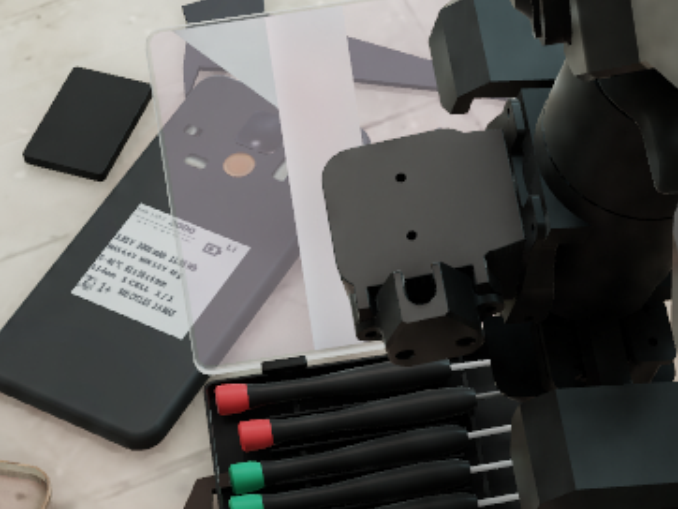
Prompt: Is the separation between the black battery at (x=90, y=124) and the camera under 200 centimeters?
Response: yep

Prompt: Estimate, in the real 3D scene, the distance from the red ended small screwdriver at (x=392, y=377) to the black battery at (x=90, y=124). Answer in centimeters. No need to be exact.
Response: 17 centimeters

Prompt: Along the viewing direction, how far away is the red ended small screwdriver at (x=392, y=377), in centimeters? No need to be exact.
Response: 104 centimeters

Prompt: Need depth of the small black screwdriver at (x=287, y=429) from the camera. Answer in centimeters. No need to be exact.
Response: 103 centimeters

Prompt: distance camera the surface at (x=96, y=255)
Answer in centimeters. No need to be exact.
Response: 109 centimeters

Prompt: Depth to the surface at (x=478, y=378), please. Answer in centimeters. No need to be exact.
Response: 105 centimeters

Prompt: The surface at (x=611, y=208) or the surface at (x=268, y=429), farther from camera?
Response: the surface at (x=268, y=429)

